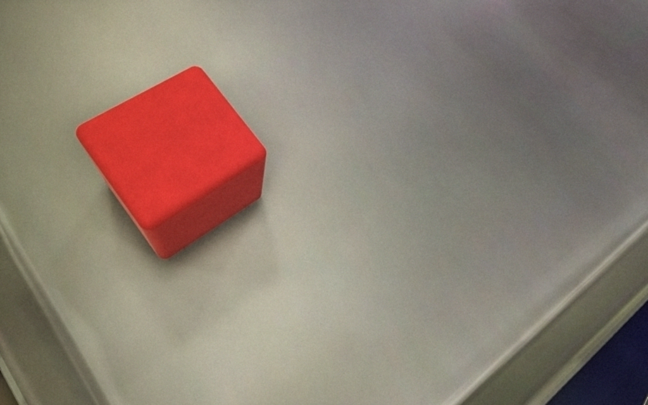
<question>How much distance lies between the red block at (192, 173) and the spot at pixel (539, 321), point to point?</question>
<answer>around 5.0 in</answer>
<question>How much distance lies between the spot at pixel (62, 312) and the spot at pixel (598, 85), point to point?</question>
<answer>around 8.9 in</answer>
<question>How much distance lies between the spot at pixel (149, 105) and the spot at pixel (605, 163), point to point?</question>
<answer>around 6.9 in</answer>
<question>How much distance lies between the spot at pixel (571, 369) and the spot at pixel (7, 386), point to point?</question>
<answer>around 6.6 in</answer>
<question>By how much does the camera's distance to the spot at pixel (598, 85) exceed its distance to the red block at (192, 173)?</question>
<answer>around 3.3 in</answer>
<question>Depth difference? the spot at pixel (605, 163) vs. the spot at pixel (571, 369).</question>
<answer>around 2.0 in</answer>
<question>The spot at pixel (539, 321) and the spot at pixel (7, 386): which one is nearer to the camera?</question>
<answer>the spot at pixel (7, 386)</answer>
